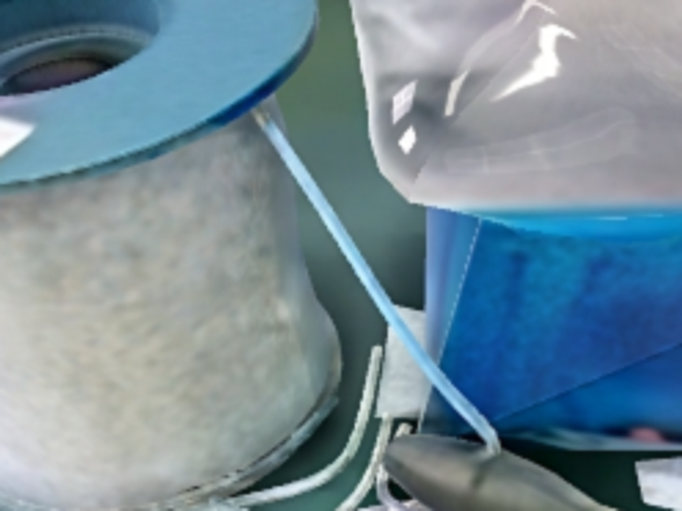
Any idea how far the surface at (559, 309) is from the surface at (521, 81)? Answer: 8.6 cm.
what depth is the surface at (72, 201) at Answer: 38.9 cm.
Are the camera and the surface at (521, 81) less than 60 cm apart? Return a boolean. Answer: True
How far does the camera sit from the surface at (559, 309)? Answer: 41.6 cm.
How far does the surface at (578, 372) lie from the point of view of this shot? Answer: 41.2 cm.
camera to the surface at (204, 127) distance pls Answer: 37.4 cm.
